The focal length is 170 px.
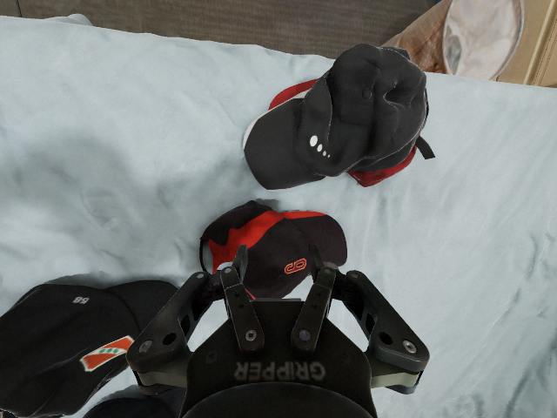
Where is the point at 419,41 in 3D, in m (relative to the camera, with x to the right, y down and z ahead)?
(0.602, -0.713, 0.717)

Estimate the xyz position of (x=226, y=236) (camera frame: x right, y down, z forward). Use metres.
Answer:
(-0.082, 0.043, 0.267)

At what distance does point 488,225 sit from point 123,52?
82.2cm

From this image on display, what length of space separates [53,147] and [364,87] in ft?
1.313

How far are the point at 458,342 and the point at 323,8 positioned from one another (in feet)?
5.232

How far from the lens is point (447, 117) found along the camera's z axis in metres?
0.319

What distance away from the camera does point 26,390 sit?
20.9 centimetres

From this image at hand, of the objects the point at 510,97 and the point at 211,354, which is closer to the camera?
the point at 211,354

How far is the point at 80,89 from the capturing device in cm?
21.9

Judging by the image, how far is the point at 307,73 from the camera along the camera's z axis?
27.5 cm

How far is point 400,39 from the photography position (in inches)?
31.64

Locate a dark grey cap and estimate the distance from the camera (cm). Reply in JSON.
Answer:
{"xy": [359, 128], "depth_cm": 21.8}

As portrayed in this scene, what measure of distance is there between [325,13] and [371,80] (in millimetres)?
1183

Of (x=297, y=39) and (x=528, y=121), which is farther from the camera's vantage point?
(x=297, y=39)

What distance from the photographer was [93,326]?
24.6cm

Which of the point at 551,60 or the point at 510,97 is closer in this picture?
the point at 510,97

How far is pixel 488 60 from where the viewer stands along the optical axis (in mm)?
770

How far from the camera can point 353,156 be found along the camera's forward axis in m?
0.239
